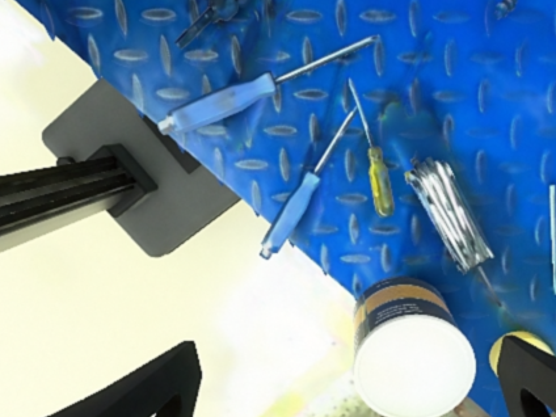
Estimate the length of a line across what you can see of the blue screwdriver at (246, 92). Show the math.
Physical size ≈ 20.0 cm
Edges: (158, 128), (374, 41)
Size in the image = √((374 - 158)² + (128 - 41)²) = 233 px
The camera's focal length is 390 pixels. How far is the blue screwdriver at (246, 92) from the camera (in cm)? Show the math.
Depth = focal length · physical size / size in the image = 390 · 20.0 / 233 = 33.5 cm
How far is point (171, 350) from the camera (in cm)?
10.2
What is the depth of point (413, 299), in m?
0.35
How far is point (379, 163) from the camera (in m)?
0.35
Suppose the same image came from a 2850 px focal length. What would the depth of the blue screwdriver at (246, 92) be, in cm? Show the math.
Depth = focal length · physical size / size in the image = 2850 · 20.0 / 233 = 244.6 cm
